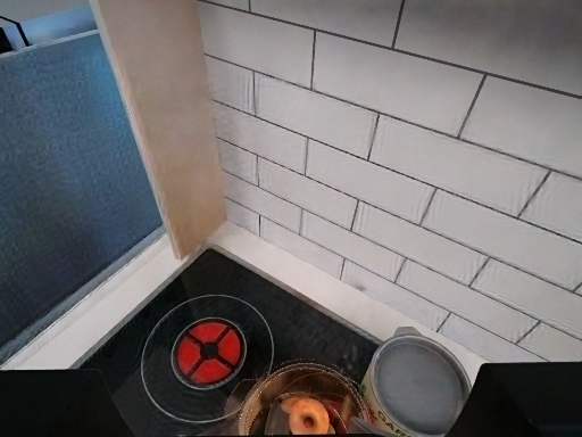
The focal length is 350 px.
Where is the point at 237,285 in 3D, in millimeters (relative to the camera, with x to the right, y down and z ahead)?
(-52, 64, 343)

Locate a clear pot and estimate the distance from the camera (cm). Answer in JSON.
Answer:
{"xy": [239, 393], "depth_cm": 23.9}

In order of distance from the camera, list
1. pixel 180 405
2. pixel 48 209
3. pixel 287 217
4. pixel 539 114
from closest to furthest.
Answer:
pixel 539 114 → pixel 180 405 → pixel 287 217 → pixel 48 209

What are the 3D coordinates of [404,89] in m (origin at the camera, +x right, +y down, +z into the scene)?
(0.066, -0.075, 0.205)

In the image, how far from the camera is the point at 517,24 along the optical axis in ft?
0.523

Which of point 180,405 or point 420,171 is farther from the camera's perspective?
point 180,405

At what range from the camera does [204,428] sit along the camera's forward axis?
258 millimetres

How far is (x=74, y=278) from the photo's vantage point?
48.9 centimetres

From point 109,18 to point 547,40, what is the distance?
0.229m

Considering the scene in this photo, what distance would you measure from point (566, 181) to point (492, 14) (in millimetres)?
94

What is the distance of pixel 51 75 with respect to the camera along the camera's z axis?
14.77 inches

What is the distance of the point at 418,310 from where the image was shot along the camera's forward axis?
316 mm

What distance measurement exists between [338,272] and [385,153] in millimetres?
149

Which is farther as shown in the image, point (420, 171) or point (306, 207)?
point (306, 207)

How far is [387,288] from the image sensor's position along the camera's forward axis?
0.323m

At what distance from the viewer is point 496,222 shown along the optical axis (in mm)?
223

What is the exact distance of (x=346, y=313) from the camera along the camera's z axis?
1.083 feet

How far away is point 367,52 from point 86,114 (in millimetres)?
361
